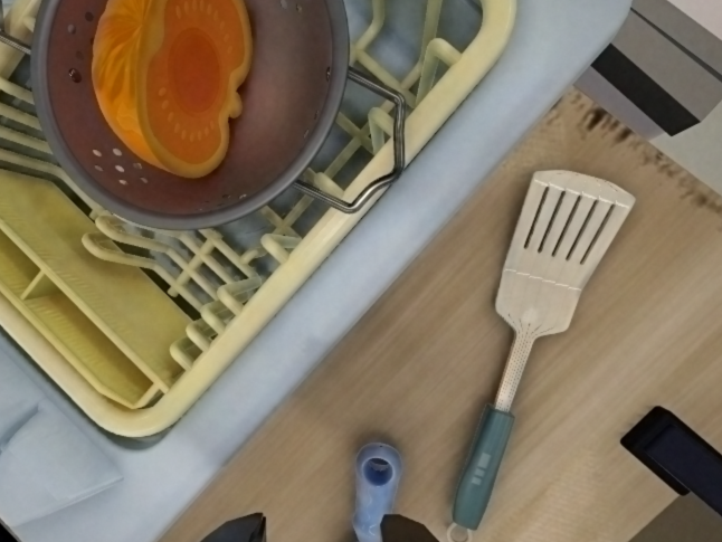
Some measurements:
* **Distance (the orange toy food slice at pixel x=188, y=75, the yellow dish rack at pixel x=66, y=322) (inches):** 3.7
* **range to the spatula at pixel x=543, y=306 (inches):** 7.8
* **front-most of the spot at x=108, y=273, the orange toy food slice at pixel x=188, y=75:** orange toy food slice at pixel x=188, y=75
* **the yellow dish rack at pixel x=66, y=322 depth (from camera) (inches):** 5.5
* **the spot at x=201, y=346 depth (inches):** 5.0
